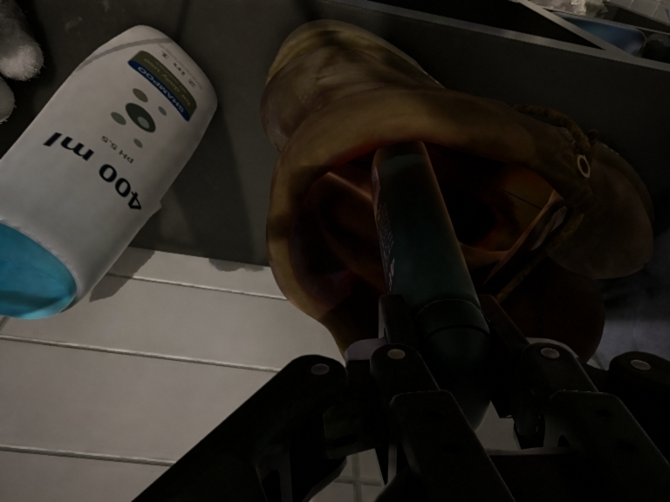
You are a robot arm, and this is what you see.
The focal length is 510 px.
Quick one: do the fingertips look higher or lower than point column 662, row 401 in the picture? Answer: In the picture, the fingertips appear higher than point column 662, row 401.
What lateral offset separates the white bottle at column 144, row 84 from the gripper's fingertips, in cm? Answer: It's 12.8 cm left.
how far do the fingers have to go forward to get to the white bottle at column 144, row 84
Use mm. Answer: 125 mm forward.
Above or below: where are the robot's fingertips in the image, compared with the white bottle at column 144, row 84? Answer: In the image, the robot's fingertips are below the white bottle at column 144, row 84.
